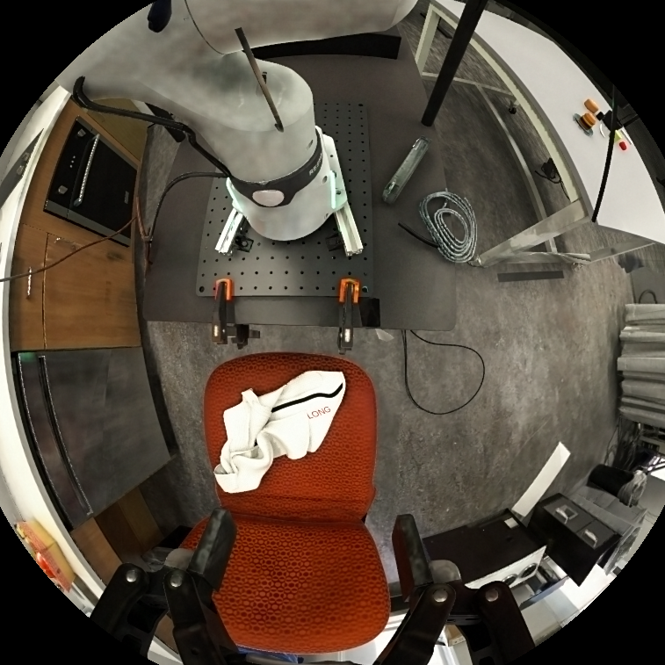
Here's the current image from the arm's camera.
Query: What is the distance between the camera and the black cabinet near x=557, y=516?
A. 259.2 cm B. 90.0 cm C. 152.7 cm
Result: B
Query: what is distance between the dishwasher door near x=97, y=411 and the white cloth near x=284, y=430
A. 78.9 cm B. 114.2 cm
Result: A
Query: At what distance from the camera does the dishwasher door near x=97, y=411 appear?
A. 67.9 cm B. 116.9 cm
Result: A
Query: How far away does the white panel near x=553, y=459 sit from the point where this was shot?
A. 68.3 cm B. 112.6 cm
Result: B
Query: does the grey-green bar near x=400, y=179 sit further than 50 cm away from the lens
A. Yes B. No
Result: B
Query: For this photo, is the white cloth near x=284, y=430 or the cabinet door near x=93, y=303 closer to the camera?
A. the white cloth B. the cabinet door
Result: A
